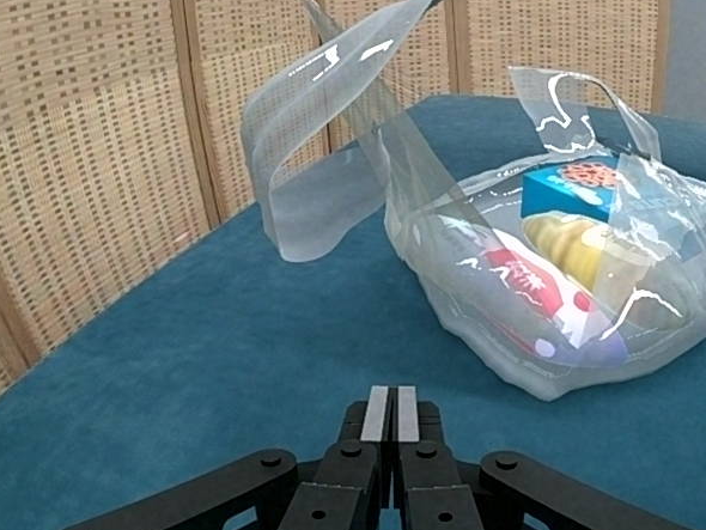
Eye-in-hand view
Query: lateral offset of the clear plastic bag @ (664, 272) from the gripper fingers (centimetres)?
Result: Right 16.8 cm.
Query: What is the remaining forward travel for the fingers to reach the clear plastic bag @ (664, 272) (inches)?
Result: 5.4 in.
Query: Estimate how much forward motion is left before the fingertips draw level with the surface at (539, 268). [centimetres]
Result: 16.1 cm.
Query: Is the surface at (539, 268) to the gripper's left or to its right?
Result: Right.
